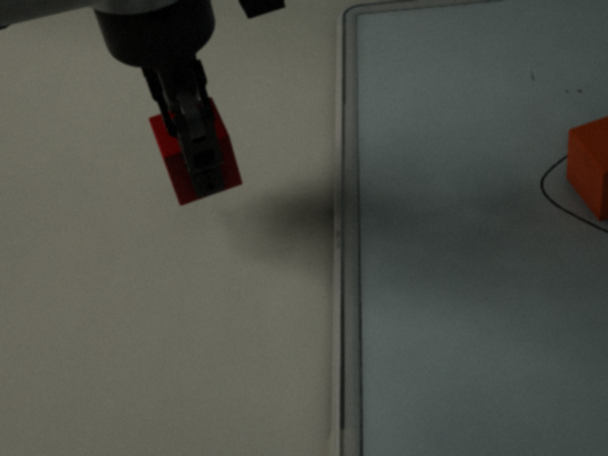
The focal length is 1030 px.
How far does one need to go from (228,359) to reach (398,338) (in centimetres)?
12.0

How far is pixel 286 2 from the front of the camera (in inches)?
39.38

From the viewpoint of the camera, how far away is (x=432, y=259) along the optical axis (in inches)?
28.90

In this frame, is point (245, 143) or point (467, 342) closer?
point (467, 342)

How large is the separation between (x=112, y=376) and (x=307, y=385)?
140 mm

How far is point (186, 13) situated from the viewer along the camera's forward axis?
0.649 metres

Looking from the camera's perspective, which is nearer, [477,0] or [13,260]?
[13,260]

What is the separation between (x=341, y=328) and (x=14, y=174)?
1.140 feet

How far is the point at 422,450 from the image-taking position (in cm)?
63.1

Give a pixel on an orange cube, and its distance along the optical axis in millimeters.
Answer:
(605, 164), 702 millimeters

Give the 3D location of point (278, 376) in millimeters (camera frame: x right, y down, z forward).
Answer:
(-17, 101, 702)

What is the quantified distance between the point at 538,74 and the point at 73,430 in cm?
46.7

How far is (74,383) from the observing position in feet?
2.371

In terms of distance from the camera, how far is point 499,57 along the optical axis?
876 mm

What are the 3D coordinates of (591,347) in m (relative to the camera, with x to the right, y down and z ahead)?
(0.186, 0.077, 0.665)

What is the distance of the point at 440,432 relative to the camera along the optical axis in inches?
25.12

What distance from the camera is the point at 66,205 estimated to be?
0.848 meters

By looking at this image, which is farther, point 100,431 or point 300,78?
point 300,78
